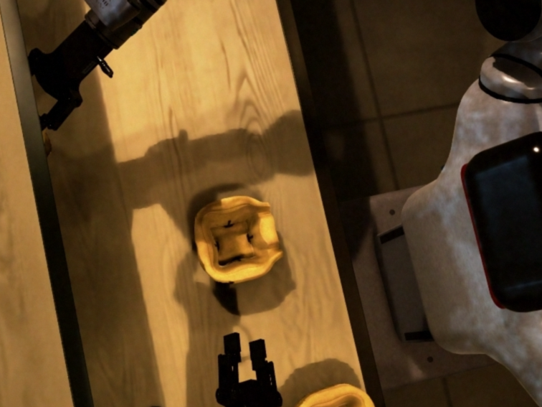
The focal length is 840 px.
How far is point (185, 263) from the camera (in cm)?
117.1
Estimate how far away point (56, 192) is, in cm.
116.9
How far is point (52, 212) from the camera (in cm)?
87.1
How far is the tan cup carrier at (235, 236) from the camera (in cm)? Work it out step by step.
True size ≈ 11.4 cm
Opposite edges: (225, 198), (248, 279)
Size in pixels = √((248 - 225)² + (279 - 198)²) = 84 px
Depth = focal length · true size / size in pixels = 840 · 11.4 / 84 = 114.0 cm
